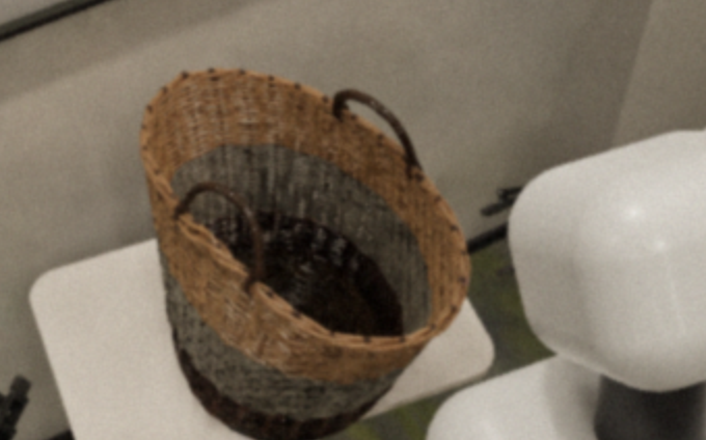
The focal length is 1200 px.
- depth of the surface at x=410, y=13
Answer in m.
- Approximately 1.92 meters
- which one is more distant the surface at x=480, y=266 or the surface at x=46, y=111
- The surface at x=480, y=266
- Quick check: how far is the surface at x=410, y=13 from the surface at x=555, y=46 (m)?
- Approximately 0.39 meters
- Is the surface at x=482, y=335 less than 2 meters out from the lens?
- Yes
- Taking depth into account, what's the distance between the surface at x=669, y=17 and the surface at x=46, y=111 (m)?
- Approximately 1.24 meters
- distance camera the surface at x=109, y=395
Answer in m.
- Approximately 1.61 meters
